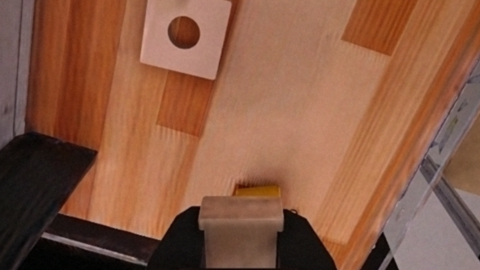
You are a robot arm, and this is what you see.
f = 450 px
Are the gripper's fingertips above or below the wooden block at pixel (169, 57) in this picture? below
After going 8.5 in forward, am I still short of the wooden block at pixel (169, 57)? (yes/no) no
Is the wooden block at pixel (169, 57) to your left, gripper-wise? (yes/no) yes
